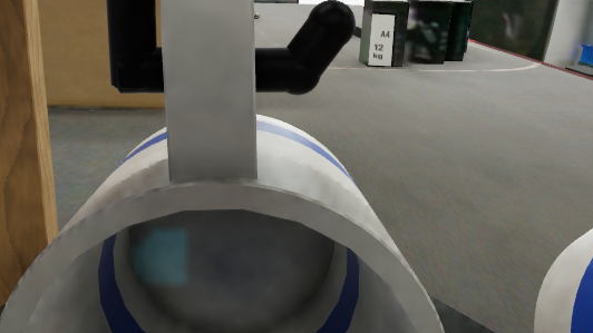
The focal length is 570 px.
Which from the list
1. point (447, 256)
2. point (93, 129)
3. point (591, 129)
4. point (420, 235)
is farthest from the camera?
point (591, 129)

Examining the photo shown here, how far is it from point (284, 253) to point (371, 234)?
2.27 inches

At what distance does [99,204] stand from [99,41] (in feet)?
2.575

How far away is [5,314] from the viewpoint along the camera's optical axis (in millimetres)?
63

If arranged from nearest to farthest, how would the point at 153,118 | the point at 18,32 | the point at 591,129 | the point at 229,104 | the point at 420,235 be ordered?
1. the point at 229,104
2. the point at 18,32
3. the point at 420,235
4. the point at 153,118
5. the point at 591,129

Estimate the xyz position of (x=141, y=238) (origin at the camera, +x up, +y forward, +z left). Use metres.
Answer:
(-0.015, 0.117, 0.033)

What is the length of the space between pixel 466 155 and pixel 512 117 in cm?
23.0

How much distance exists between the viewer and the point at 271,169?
69mm

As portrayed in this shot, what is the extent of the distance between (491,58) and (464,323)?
145.9 centimetres

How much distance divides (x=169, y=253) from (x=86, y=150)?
1.881ft

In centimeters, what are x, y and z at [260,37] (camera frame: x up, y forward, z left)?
(37.8, 164.6, 10.7)

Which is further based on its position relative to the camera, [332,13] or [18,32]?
[18,32]

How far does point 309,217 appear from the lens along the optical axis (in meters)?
0.063

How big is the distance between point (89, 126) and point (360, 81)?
54.6 centimetres

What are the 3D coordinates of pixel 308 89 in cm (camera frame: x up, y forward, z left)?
(1.0, 7.5, -0.1)

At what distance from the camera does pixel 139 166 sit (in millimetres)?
77

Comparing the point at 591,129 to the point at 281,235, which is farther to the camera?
the point at 591,129

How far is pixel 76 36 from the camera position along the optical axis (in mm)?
778

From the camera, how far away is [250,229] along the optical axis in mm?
118

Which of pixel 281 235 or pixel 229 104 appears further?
pixel 281 235

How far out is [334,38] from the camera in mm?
72

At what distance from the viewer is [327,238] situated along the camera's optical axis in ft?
0.395

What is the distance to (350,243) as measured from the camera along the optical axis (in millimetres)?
65
